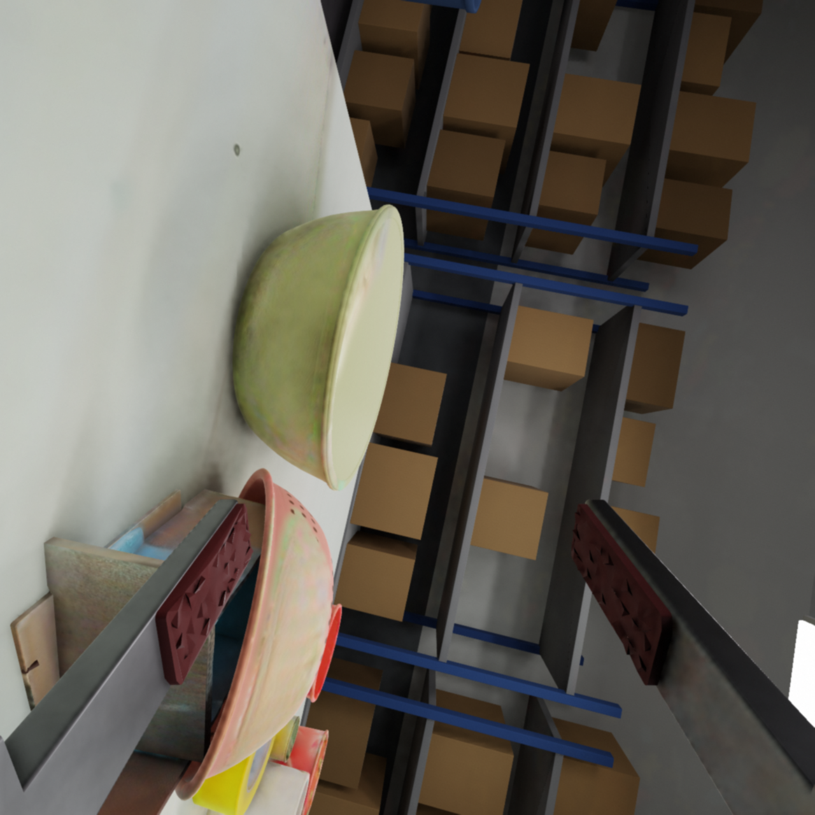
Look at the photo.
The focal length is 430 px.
Tell me how much farther the gripper must advance to line up with the pink colander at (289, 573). In cm, please.
Looks like 14.5cm.
Is the pink colander leftward or rightward of the gripper?
I'd say left.
which one closer to gripper, the spot at (66, 332) or the spot at (159, 710)?
The answer is the spot at (66, 332).
how much do we shift the wrist sideways to center the fingers on the spot at (64, 240)
In cm, please.
Around 16.7cm to the left.
how far ahead along the gripper direction is the spot at (64, 240)
In cm, please.
About 12.2cm along the axis.
Report the pink colander's offset above or below the gripper's aim line in the gripper's own frame. In cm, please.
Target offset 12.9cm down.
